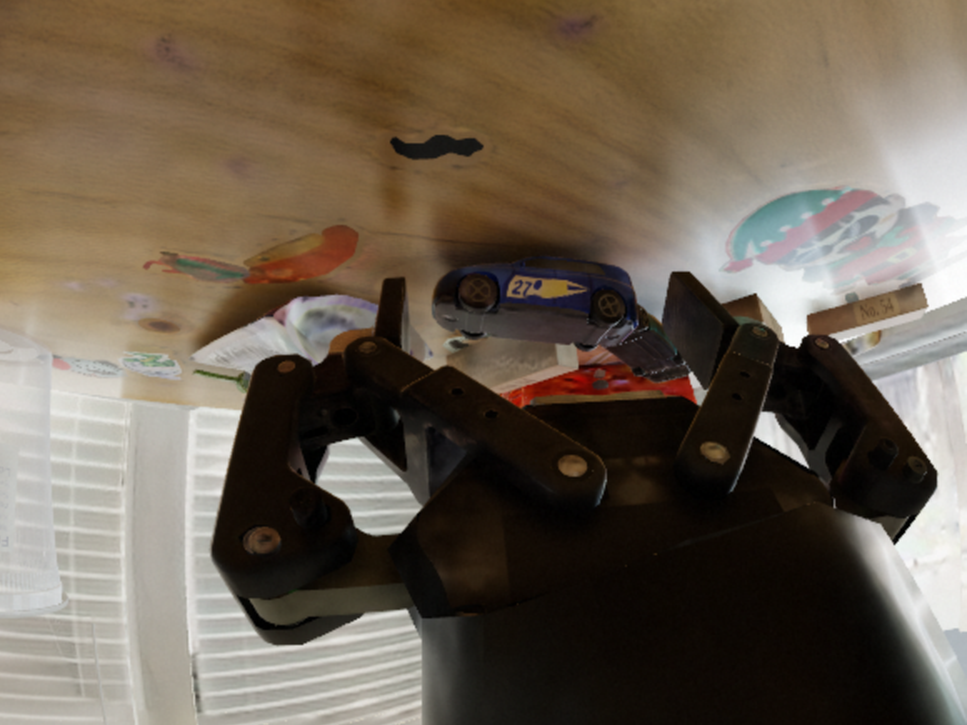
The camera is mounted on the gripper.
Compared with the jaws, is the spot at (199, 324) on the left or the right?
Should be left.
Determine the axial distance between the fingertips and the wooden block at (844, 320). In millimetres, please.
Roughly 33 mm.
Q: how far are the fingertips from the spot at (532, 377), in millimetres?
That's about 66 mm.
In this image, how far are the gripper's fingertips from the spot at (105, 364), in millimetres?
My estimate: 246 mm.
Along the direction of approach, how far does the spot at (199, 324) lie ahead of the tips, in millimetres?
It's 29 mm.
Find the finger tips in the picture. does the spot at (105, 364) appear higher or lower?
The spot at (105, 364) is lower in the picture.
